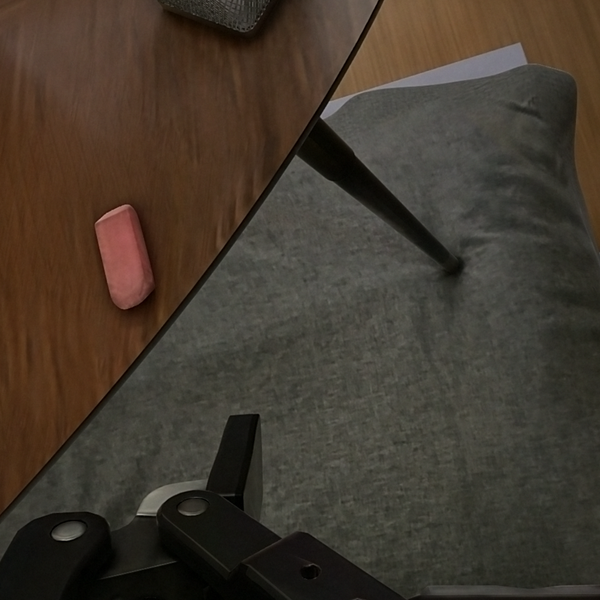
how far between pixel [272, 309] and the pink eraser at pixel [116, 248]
Approximately 52.0cm.
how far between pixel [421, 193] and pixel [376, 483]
Approximately 37.1cm.
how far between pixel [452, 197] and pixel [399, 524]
Approximately 40.9cm.
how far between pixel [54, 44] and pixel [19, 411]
Approximately 21.9cm.
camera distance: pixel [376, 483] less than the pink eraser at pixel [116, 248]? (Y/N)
N.
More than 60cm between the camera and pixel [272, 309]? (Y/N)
Y.
